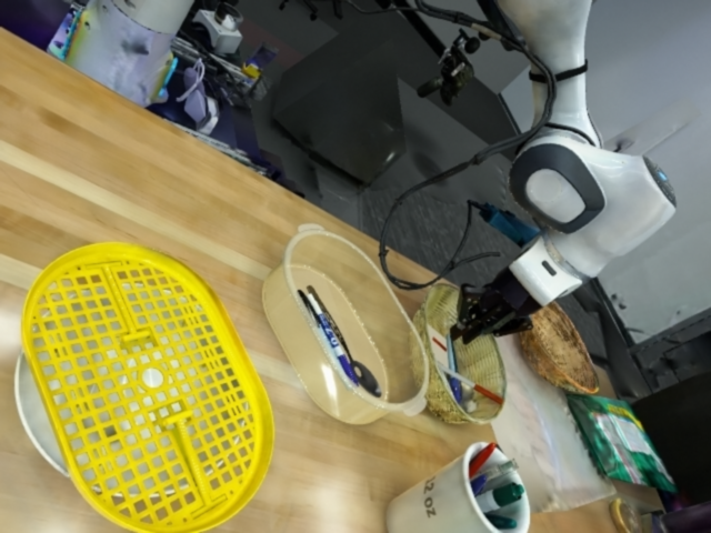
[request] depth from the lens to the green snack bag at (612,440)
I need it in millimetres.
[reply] 910 mm
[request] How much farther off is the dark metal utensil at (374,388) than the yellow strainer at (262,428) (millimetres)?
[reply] 220 mm
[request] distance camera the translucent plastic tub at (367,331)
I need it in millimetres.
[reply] 703 mm
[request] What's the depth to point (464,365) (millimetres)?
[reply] 793 mm
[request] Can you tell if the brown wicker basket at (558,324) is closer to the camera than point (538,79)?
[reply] No
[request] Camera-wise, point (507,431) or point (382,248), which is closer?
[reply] Point (382,248)
